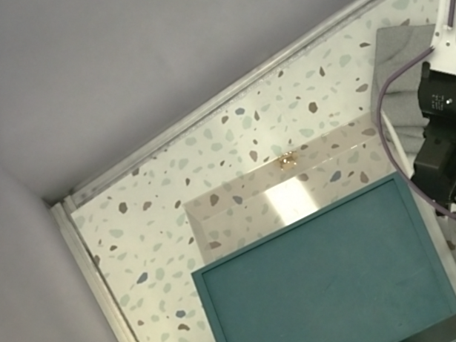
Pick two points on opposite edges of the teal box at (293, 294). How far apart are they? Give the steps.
Actual size ≈ 34.3 cm
Edges: (212, 334), (438, 224)
Apparent size = sqrt((438 - 212)^2 + (334 - 224)^2) = 251 px
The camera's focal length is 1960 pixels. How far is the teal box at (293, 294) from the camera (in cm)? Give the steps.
Distance = focal length * actual size / apparent size = 1960 * 34.3 / 251 = 267.8 cm
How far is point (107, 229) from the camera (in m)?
2.965
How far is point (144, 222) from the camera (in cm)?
295.0
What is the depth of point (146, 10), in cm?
280.9
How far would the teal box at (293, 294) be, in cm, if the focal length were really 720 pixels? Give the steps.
Distance = focal length * actual size / apparent size = 720 * 34.3 / 251 = 98.4 cm
